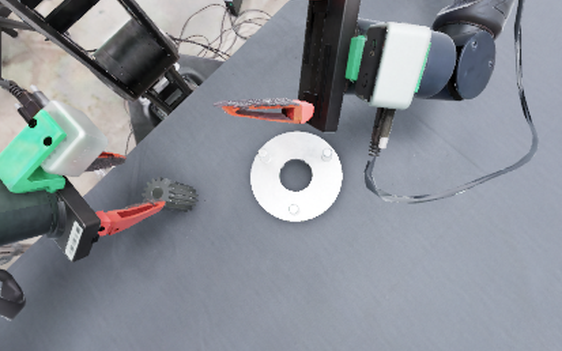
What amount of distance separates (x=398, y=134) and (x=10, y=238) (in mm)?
439

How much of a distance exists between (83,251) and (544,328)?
533 mm

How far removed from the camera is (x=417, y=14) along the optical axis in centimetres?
44.3

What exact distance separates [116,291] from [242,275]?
196 millimetres

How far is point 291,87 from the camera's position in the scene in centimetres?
44.6

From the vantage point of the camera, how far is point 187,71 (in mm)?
1176

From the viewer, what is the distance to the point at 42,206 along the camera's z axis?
21.7 centimetres

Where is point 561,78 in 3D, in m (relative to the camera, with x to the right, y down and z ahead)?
(0.419, -0.142, 0.385)

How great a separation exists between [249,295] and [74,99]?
1.771m

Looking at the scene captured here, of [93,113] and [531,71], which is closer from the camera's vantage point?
[531,71]

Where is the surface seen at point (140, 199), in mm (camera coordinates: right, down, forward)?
(-219, 41, 439)

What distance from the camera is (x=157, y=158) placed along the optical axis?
1.482ft

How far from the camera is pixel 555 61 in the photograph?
0.392 m

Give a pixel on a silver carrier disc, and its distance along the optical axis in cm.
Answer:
[306,204], 39.0 cm

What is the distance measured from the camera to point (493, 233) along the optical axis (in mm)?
350

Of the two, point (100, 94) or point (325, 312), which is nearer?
point (325, 312)

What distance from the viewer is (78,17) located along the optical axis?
0.541 meters

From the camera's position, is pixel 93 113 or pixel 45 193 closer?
pixel 45 193
